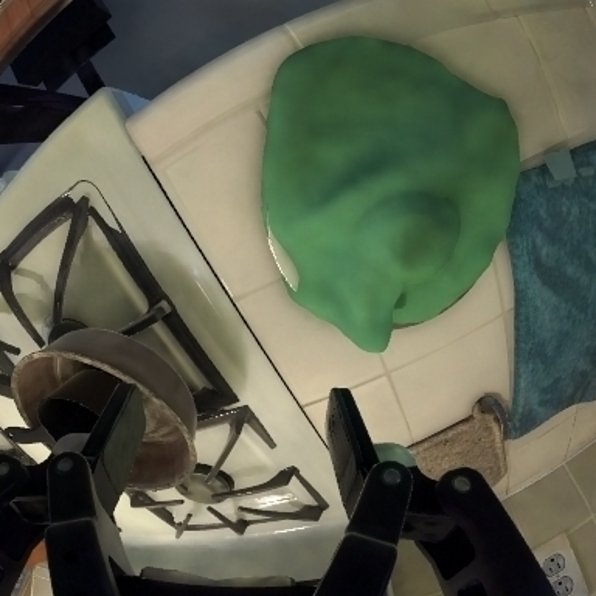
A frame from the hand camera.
Question: Given the gripper's current pointing direction, how far ahead of the fingertips is the blue towel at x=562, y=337?
A: 7.6 centimetres B: 3.5 centimetres
Answer: A

Question: Are the gripper fingertips closer than 10 centimetres to the point at x=142, y=151?
A: No B: Yes
Answer: A

Question: how far should the hand go to the side and up or down to be in front of the grate at x=317, y=511
A: right 8.9 centimetres, up 30.3 centimetres B: left 8.9 centimetres, down 30.3 centimetres C: left 8.9 centimetres, up 30.3 centimetres D: right 8.9 centimetres, down 30.3 centimetres
Answer: D

